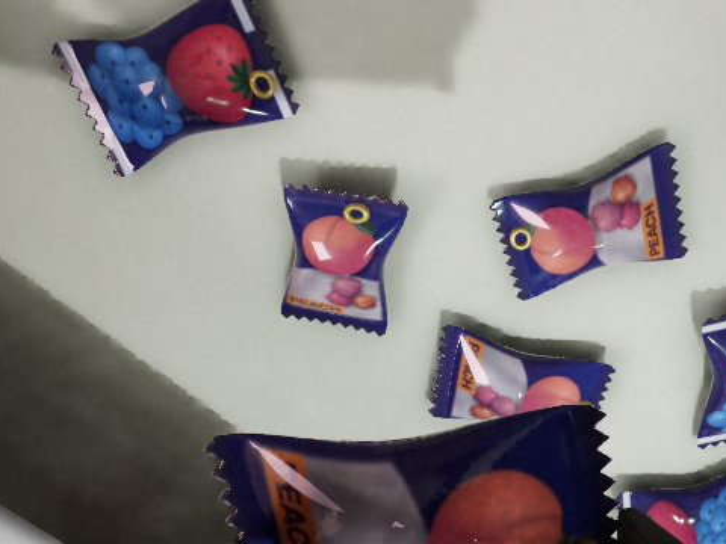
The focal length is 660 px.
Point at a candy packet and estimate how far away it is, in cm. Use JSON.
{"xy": [209, 86], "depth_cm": 18.3}
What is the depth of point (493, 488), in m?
0.09
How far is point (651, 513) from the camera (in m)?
0.24
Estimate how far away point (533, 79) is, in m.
0.19
